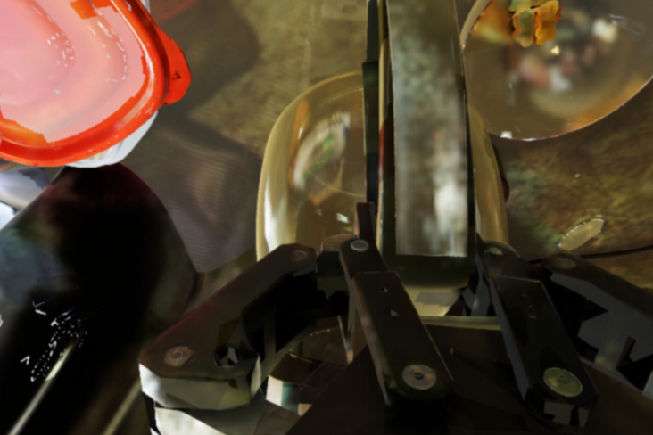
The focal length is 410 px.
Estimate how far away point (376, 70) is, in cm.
21.4
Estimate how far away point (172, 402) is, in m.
0.08
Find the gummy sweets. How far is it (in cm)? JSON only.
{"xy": [549, 11], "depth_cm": 25.4}
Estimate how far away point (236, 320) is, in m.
0.09
